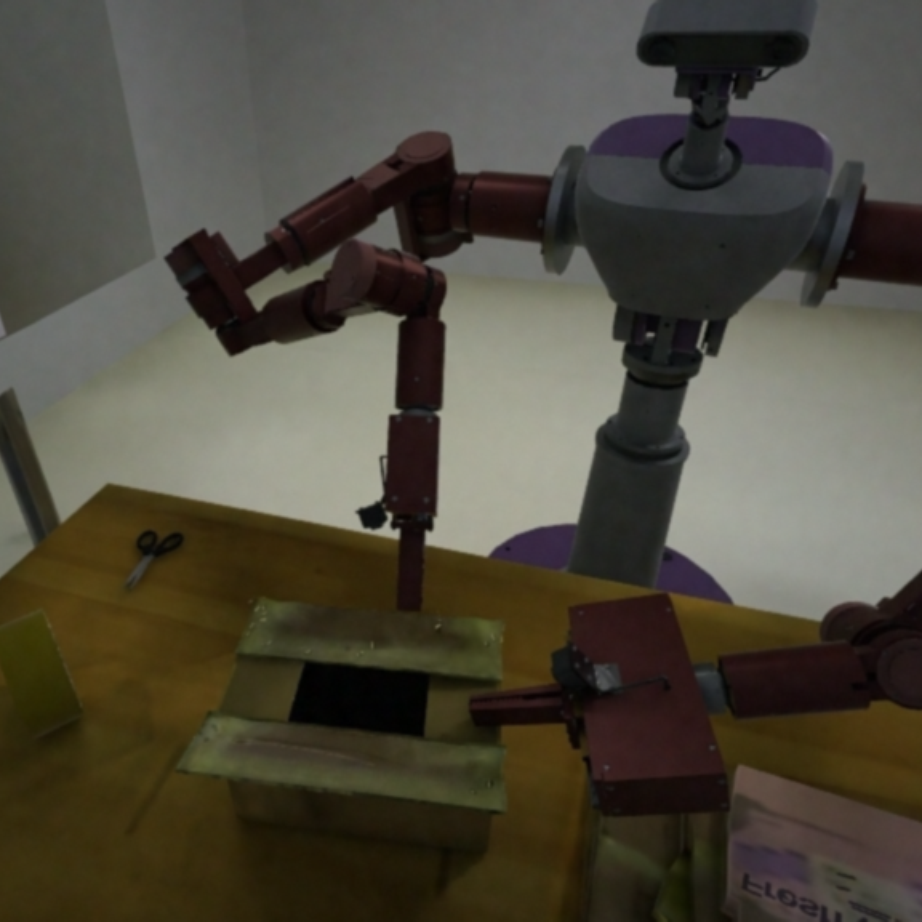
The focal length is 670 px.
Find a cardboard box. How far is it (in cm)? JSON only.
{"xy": [290, 703], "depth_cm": 56.8}
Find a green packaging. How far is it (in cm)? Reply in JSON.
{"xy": [669, 897], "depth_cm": 53.6}
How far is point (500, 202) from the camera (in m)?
0.964
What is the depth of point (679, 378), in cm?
107.6
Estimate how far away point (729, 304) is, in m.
0.907
